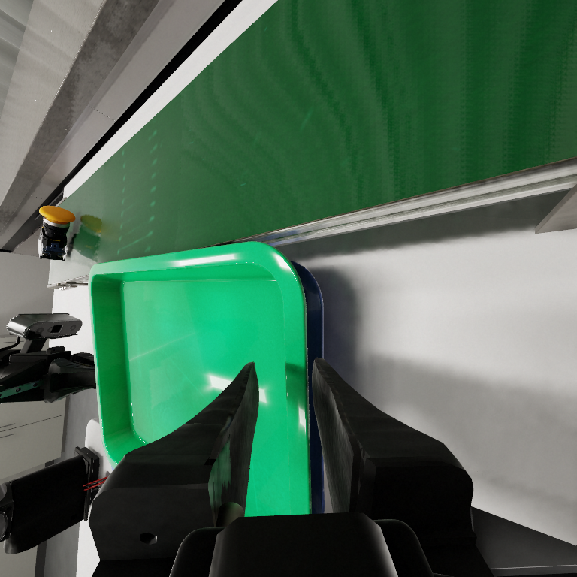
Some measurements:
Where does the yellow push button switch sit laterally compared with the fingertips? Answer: 334 mm left
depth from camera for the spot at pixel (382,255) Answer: 165 mm
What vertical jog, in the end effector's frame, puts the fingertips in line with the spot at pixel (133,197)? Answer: 102 mm up
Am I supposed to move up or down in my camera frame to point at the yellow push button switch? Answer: up
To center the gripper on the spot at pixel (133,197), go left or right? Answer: left
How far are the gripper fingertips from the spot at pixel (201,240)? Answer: 113 mm
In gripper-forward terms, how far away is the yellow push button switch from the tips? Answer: 252 mm
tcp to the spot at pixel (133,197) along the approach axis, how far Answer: 166 mm
